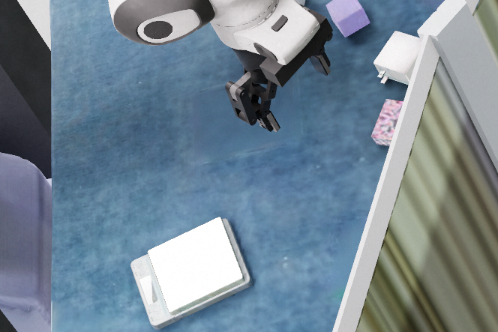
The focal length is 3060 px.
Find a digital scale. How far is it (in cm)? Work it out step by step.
Pixel: (172, 276)
Edge pixels: (141, 295), (239, 249)
Span in the image = √((239 - 141)² + (295 - 249)²) = 108 px
Real span ≈ 13.2 cm
Depth = focal length × real span / span in the image = 3060 × 13.2 / 108 = 374.0 cm
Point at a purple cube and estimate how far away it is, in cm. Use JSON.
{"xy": [354, 20], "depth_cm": 381.9}
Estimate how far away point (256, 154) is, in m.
3.77
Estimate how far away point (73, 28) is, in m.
3.98
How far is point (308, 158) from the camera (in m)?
3.74
